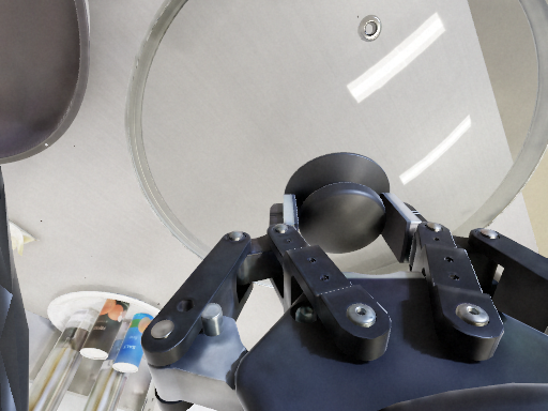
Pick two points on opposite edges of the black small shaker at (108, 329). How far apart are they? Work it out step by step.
Real span ~ 4.0 cm
Edge pixels: (94, 323), (117, 334)
Apparent span = sqrt((117 - 94)**2 + (334 - 323)**2) = 25 px
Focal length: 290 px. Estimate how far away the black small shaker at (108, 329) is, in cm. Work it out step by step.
Distance = focal length * real span / apparent span = 290 * 4.0 / 25 = 46.4 cm
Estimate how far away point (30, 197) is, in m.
0.369
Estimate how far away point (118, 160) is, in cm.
33.1
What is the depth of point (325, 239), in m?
0.150
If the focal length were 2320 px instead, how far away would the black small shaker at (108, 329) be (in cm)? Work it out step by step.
Distance = focal length * real span / apparent span = 2320 * 4.0 / 25 = 371.2 cm
